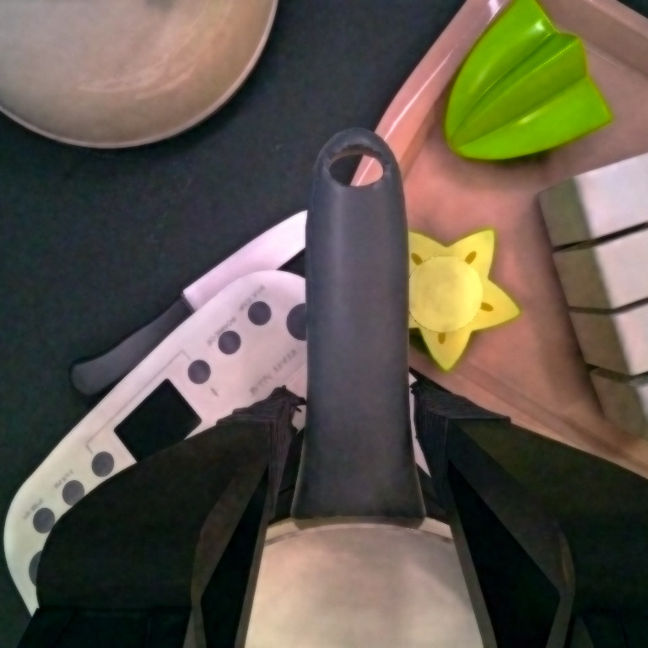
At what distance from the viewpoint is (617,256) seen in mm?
183

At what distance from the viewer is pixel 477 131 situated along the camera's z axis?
194 mm

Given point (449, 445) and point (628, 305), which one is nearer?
point (449, 445)

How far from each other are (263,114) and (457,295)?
10.2 cm

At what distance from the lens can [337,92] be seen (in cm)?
21.9

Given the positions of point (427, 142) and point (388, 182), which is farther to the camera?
point (427, 142)

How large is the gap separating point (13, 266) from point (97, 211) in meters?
0.039

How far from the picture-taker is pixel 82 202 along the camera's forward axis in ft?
0.731

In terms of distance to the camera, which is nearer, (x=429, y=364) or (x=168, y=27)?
(x=168, y=27)

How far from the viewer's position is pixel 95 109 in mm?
183

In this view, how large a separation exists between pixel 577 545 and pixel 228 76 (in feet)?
0.595

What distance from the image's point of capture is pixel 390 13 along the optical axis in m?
0.217

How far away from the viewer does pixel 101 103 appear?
180 millimetres

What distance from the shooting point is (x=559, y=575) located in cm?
7.4

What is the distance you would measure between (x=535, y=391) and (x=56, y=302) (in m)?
0.190

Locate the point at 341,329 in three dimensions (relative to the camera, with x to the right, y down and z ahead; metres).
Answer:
(0.004, 0.001, 0.129)

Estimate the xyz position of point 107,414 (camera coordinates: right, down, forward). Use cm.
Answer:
(-7.7, 3.2, 20.4)

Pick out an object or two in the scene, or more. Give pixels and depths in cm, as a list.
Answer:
- white sushi roll (619, 198): 18.2 cm
- green half star fruit (527, 105): 18.6 cm
